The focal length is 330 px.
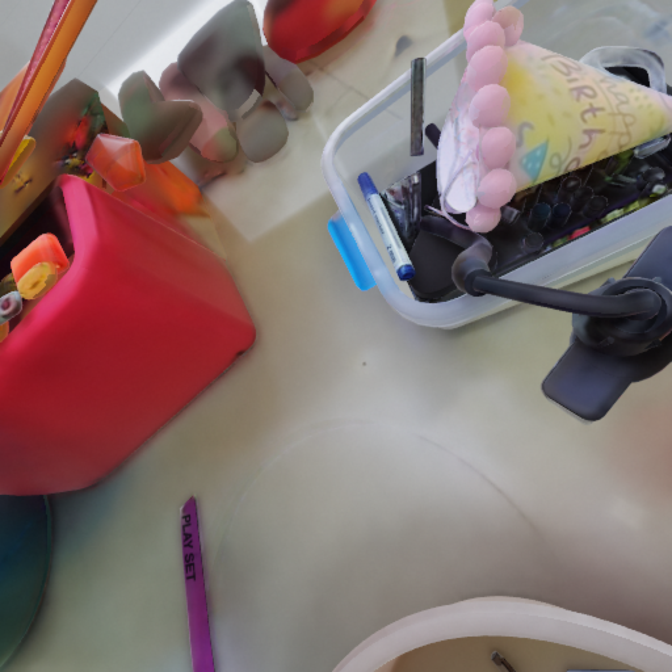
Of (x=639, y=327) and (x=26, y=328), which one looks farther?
(x=26, y=328)

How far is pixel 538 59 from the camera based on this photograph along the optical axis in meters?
0.214

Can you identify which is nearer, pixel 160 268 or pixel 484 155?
pixel 484 155

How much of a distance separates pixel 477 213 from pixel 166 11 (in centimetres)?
105.6

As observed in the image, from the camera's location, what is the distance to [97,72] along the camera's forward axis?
0.867m

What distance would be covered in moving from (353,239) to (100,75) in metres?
1.029

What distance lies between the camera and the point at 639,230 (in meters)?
0.191

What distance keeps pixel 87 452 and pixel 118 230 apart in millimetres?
304

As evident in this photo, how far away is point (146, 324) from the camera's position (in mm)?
298

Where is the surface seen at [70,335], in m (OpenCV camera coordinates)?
(-0.202, -0.001, 0.253)

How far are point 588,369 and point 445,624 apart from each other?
0.597 feet

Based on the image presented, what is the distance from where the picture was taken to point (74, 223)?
23.5 centimetres

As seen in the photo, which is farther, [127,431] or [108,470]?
[108,470]

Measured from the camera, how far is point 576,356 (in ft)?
0.420

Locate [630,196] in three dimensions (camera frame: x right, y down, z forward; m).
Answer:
(0.223, -0.106, 0.251)

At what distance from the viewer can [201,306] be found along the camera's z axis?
1.141ft

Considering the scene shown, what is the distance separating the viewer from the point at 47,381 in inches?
10.85
